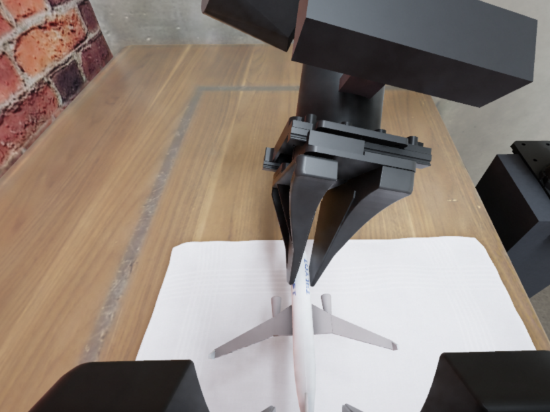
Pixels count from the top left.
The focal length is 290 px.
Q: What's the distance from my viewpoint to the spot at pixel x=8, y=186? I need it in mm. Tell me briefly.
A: Its depth is about 488 millimeters.
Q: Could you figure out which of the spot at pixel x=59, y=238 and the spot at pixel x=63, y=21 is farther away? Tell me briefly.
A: That's the spot at pixel x=63, y=21.
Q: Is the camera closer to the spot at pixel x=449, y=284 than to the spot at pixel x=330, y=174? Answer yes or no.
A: no
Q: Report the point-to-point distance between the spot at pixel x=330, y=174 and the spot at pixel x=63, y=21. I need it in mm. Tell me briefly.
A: Roughly 726 millimeters.
